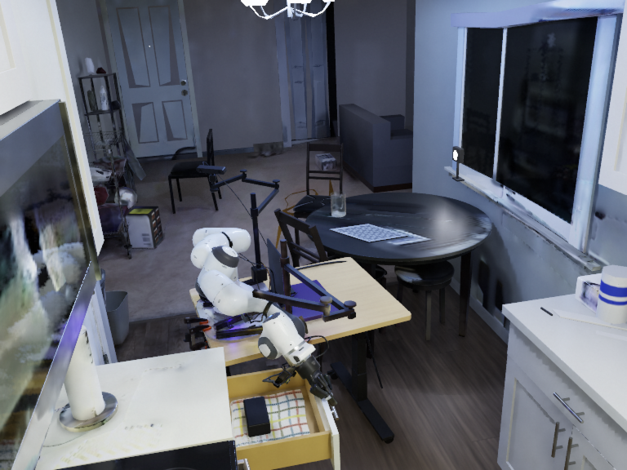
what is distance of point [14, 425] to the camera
0.73 meters.
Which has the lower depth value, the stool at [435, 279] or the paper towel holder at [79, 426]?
The paper towel holder.
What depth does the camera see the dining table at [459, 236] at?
3.34 meters.
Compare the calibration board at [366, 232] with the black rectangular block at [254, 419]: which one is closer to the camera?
The black rectangular block.
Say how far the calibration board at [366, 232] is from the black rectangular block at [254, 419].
1.79 meters.
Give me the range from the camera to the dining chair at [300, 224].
3.28 meters.
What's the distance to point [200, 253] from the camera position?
2.16 meters.
